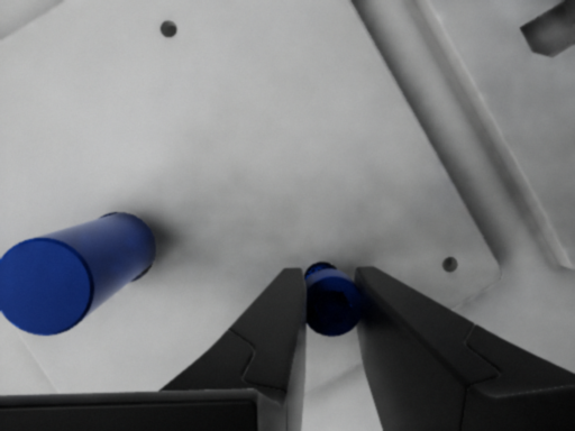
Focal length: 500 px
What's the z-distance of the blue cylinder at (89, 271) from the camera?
8.1 centimeters.
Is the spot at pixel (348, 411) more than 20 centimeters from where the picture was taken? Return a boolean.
False
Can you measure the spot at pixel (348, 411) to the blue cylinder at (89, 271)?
8.5 centimeters.
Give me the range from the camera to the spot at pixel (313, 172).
12.1 centimeters.
